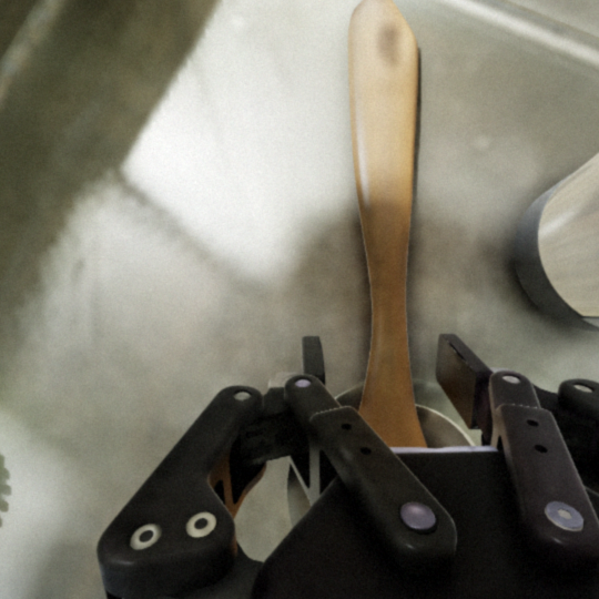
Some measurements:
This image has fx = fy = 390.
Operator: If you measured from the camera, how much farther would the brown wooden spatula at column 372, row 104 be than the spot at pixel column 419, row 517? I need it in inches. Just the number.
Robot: 4.8
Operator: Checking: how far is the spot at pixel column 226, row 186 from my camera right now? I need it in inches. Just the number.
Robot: 7.9
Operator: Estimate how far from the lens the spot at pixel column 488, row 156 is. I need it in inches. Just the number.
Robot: 7.6
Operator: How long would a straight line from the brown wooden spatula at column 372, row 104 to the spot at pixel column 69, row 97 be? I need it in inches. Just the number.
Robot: 6.4
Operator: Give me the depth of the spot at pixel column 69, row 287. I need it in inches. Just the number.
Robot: 7.8
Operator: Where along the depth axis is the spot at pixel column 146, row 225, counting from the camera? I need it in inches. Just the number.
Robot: 7.9
